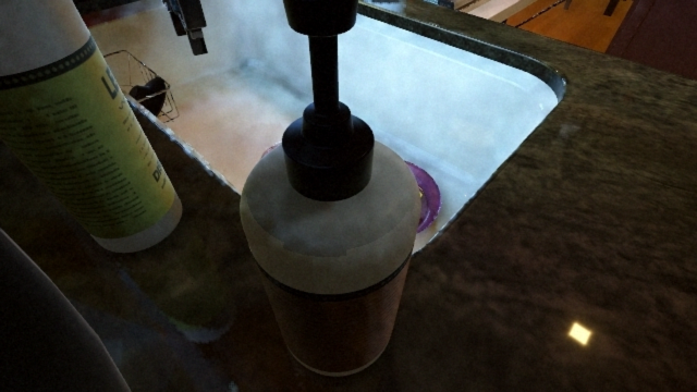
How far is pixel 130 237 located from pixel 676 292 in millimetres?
365

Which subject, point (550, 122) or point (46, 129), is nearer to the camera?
point (46, 129)

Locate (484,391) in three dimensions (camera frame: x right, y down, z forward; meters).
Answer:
(0.073, 0.106, 0.185)

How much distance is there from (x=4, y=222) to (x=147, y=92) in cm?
35.1

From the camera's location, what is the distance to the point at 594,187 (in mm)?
289

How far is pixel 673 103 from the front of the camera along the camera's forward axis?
37.6 centimetres

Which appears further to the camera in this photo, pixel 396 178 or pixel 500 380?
pixel 500 380

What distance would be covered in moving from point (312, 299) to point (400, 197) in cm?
4.6

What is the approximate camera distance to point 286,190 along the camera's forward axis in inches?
4.40

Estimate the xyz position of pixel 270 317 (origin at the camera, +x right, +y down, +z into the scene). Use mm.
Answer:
(-48, 76, 213)

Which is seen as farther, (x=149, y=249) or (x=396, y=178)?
(x=149, y=249)

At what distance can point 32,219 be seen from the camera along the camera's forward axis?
26.5cm

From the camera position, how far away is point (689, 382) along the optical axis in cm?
18.9

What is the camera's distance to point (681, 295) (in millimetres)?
223

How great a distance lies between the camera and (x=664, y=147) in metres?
0.326

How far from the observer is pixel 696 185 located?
0.291 metres

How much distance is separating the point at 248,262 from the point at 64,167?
11.7 cm
